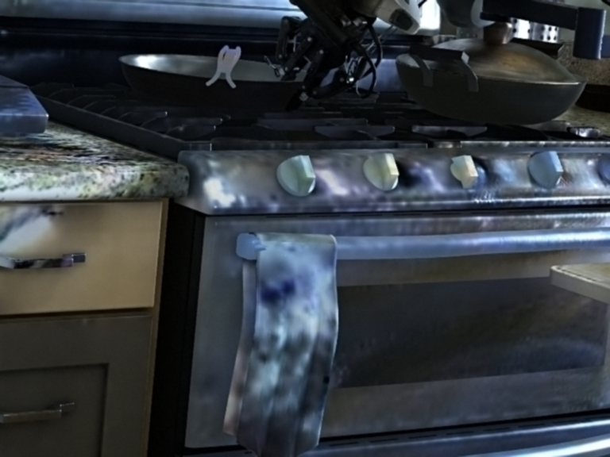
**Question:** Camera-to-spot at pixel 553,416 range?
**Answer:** In camera coordinates, the spot at pixel 553,416 has a depth of 2.79 metres.

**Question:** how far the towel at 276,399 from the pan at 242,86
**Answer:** The Euclidean distance from the towel at 276,399 to the pan at 242,86 measures 0.47 metres.

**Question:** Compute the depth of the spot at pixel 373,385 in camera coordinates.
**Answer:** The depth of the spot at pixel 373,385 is 2.55 metres.

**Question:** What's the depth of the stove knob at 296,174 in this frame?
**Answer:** The camera is separated from the stove knob at 296,174 by 2.43 metres.

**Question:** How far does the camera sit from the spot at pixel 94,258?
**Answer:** The spot at pixel 94,258 is at a depth of 2.37 metres.

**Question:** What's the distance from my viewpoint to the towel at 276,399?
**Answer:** From the viewpoint of this photo, the towel at 276,399 is 2.40 metres away.

